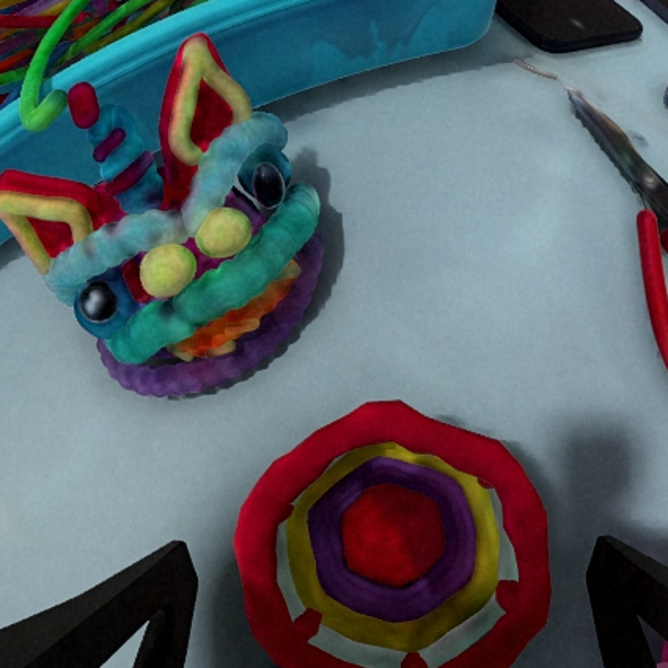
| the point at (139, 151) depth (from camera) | 12.5 cm |
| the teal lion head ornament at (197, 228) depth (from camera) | 13.5 cm |
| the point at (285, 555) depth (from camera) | 11.4 cm |
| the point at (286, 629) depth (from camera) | 9.8 cm |
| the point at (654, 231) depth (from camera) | 15.8 cm |
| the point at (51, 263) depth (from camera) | 14.4 cm |
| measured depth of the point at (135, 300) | 14.3 cm |
